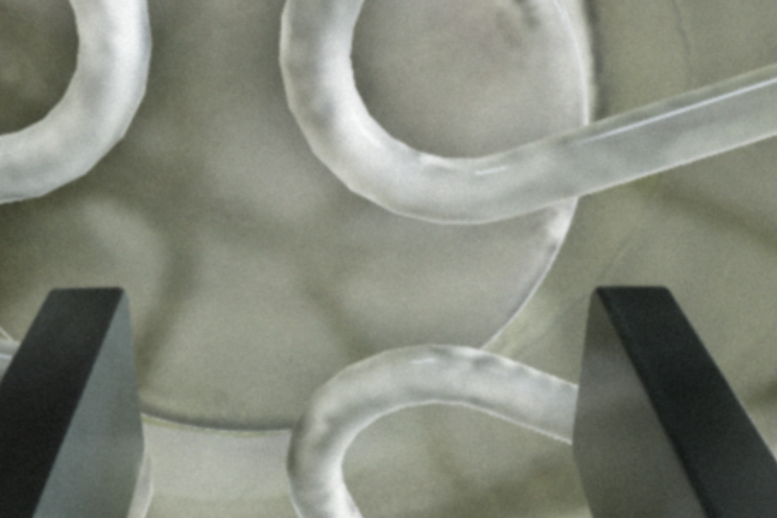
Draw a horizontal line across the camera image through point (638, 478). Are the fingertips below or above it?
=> above
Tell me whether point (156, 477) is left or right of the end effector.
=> left
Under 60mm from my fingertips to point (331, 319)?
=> yes
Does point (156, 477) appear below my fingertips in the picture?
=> yes
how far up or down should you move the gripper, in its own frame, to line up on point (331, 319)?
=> down 16mm
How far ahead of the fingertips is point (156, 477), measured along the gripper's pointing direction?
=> approximately 62mm
